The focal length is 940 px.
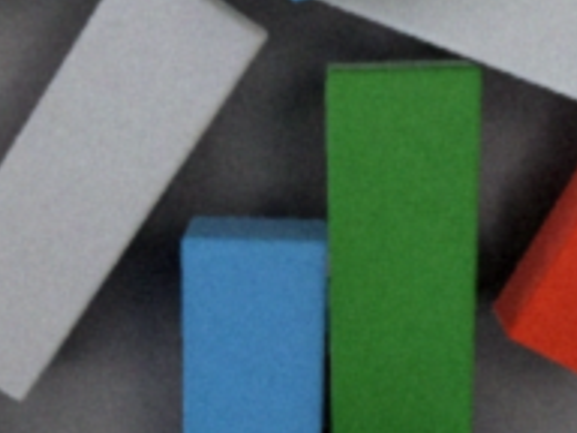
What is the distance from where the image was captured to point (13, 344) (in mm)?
108

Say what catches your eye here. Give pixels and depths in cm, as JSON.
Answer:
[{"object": "green block", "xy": [383, 208], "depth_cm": 10.3}, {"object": "blue block", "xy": [262, 284], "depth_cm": 10.5}, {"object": "white block", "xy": [88, 127], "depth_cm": 10.2}]

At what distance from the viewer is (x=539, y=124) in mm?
111

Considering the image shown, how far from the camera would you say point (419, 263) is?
0.10 m

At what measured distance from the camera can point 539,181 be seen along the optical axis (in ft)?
0.37

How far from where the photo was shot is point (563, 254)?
0.10 metres

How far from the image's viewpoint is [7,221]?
10.4 centimetres

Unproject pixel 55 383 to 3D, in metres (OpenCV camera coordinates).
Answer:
(-0.030, 0.022, 0.120)

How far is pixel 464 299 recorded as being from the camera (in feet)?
0.34

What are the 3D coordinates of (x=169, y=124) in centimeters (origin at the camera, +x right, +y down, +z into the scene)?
(-1.3, -1.0, 10.2)

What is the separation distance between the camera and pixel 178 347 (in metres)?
0.12
